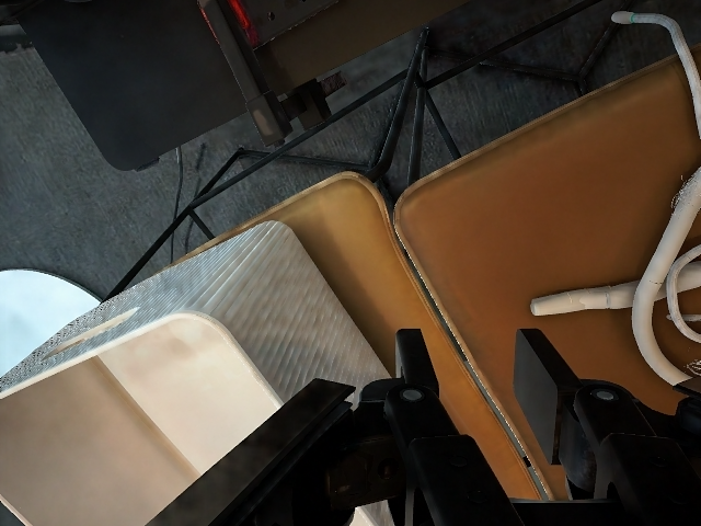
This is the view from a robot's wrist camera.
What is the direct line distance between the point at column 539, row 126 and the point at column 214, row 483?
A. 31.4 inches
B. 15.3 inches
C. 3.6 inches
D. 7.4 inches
B

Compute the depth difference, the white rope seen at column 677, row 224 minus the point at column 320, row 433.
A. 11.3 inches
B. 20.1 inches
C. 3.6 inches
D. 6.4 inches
A

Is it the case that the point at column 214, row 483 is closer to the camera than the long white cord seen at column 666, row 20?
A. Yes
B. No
A

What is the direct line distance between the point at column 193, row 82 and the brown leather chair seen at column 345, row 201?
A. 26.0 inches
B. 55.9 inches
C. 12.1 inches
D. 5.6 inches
D

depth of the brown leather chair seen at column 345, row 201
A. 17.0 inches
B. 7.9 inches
A

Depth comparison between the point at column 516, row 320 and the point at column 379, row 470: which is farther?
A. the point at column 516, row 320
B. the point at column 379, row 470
A

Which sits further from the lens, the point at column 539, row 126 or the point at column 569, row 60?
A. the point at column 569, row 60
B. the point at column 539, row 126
A

